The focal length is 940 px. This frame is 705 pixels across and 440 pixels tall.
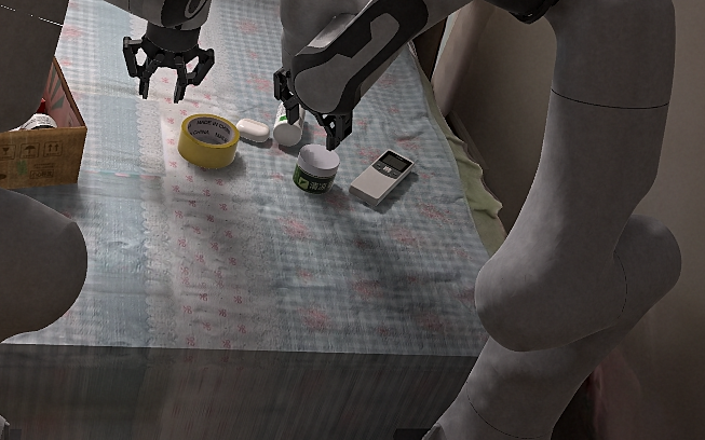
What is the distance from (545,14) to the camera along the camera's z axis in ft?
2.880

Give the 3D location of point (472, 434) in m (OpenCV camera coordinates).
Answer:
(0.134, 0.240, 1.053)

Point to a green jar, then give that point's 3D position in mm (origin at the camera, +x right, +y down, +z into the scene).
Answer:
[308,180], at (-71, -63, 1504)

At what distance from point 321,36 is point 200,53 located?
276 millimetres

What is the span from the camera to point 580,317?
88.1 cm

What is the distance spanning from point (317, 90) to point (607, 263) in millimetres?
454

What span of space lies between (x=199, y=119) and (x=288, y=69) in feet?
0.855

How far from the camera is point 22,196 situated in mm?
755

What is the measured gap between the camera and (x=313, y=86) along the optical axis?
3.848ft

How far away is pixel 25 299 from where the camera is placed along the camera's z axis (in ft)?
2.369

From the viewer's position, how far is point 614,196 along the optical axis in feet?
2.838

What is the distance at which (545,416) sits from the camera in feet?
3.329

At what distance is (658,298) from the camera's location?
3.175 ft

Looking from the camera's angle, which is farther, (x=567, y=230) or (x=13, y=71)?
(x=567, y=230)

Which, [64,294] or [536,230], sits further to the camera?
[536,230]

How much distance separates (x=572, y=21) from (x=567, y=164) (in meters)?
0.131

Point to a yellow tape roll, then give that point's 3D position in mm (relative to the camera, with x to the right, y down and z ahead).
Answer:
[216, 157], at (-215, -98, 1489)

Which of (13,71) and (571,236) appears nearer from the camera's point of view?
(13,71)

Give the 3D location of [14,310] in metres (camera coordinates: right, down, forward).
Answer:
(-0.259, 0.069, 0.726)
